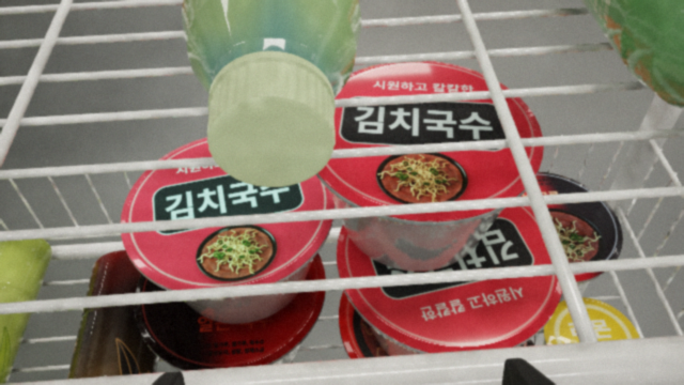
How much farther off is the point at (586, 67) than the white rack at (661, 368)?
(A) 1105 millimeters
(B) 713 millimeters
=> A
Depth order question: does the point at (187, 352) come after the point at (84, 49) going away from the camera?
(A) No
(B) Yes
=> A
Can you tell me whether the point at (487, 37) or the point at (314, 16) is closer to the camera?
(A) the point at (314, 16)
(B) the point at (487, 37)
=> A
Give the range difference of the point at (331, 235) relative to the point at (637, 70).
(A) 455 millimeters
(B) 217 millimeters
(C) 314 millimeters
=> C
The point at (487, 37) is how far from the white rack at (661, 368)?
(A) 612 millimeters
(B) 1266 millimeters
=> B
